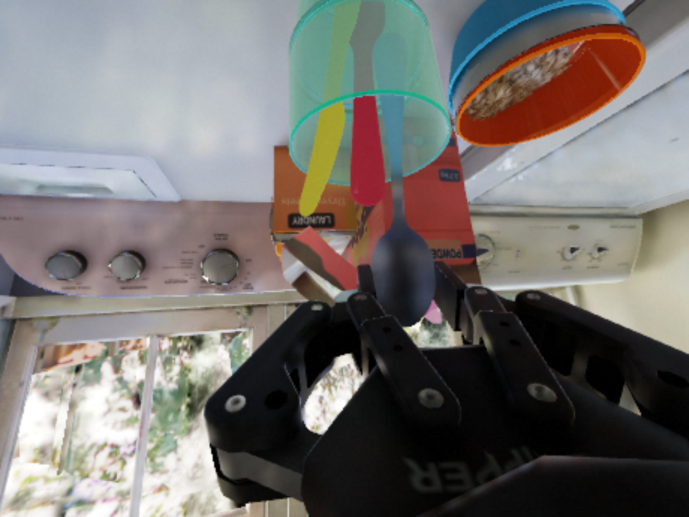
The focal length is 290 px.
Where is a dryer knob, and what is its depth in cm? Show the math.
Location: (57, 264)
Opposite edges: (66, 250), (66, 279)
Span in the image = 279 - 250 = 29 px
Real span ~ 5.0 cm
Distance from the camera = focal length * real span / span in the image = 290 * 5.0 / 29 = 50.0 cm
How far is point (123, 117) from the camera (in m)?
0.314
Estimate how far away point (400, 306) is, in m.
0.159
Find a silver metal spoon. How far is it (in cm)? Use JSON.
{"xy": [399, 246], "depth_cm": 17.2}
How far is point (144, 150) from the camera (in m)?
0.374
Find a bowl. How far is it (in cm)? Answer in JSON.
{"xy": [523, 42], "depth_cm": 18.3}
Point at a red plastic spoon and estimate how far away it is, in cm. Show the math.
Location: (366, 162)
Opposite edges: (352, 150), (381, 150)
Span in the image = 381 - 352 = 29 px
Real span ~ 1.9 cm
Distance from the camera = focal length * real span / span in the image = 290 * 1.9 / 29 = 19.0 cm
